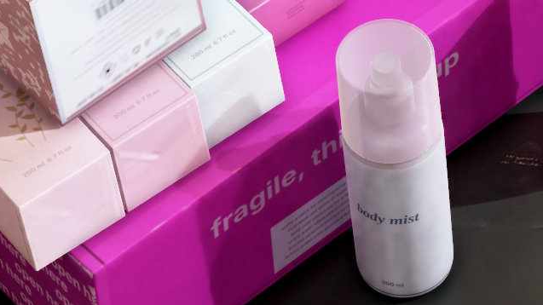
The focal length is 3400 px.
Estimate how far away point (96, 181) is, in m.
1.697
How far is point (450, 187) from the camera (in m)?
1.850
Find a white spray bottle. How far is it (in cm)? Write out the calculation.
Position in the image: (403, 221)
Opposite edges: (351, 217), (449, 205)
Size in the image = √((449 - 351)² + (217 - 205)²) = 99 px
True size ≈ 5.2 cm
Depth = focal length × true size / size in the image = 3400 × 5.2 / 99 = 178.6 cm
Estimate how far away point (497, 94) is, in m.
1.850
